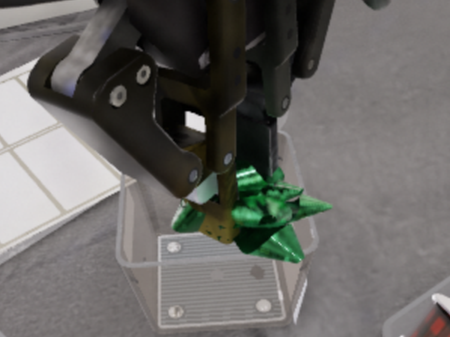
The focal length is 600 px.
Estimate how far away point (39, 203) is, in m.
0.44
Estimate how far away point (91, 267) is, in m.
0.39
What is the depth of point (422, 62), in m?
0.53
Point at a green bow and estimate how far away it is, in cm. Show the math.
Location: (264, 229)
Opposite edges: (267, 258), (284, 180)
Apparent size = √((284 - 267)² + (258 - 180)²) = 80 px
Physical size ≈ 3.1 cm
Depth = focal length · physical size / apparent size = 600 · 3.1 / 80 = 23.2 cm
